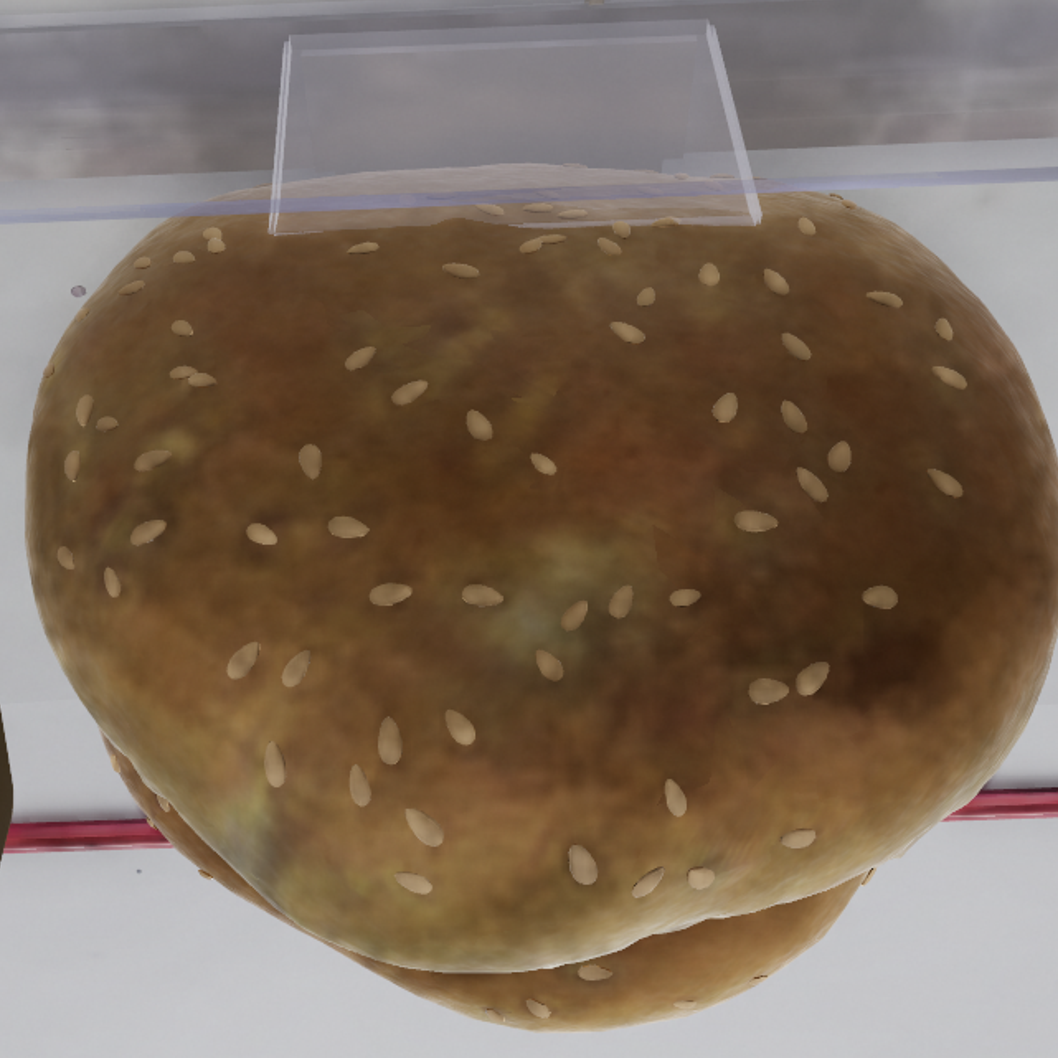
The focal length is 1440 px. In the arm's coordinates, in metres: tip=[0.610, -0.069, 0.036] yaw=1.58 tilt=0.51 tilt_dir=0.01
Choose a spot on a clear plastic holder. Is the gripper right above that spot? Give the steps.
Clear plastic holder: at (198, 106)
Where the gripper would land: (527, 168)
Error right in the image ≈ -0.032 m
Error up in the image ≈ 0.015 m
Image right, in the arm's axes = (cos(yaw), sin(yaw)) = (cos(1.58), sin(1.58)) = (-0.009, 1.000)
Image up, in the arm's axes = (-sin(yaw), cos(yaw)) = (-1.000, -0.009)
Move = error right × image right + error up × image up = -0.032 × (-0.009, 1.000) + 0.015 × (-1.000, -0.009) = (-0.015, -0.032) m
Goal = tip + move = (0.610, -0.069) + (-0.015, -0.032) = (0.595, -0.101) m
Distance to move = √((-0.015)² + (-0.032)²) = 0.035 m
Lined up (within 0.02 m)? 0.035 ≥ 0.02, so no
